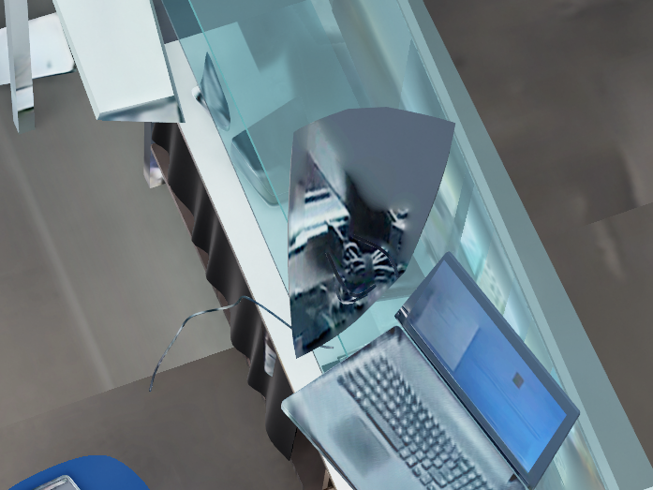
what is distance of pixel x=232, y=334 to the camera
A. 5.35 meters
B. 2.83 meters
Answer: A
Which is at less depth: the open laptop located at x=411, y=433 or pixel x=80, y=348?
A. pixel x=80, y=348
B. the open laptop located at x=411, y=433
Answer: B
Need depth of pixel x=34, y=381 from the camera.
A. 2.86 meters
B. 1.44 meters
C. 11.17 meters
D. 5.65 meters
Answer: D
how far the open laptop located at x=411, y=433 from pixel x=80, y=348
A. 1.42 meters
B. 2.26 meters
C. 3.58 meters
Answer: A
How far into the scene is pixel x=111, y=394, counting from the camera?
A. 5.65 meters
B. 11.10 meters
Answer: A
Find the depth of pixel x=93, y=148.
A. 11.32 meters
B. 5.95 meters
C. 3.13 meters
D. 21.53 meters
Answer: B
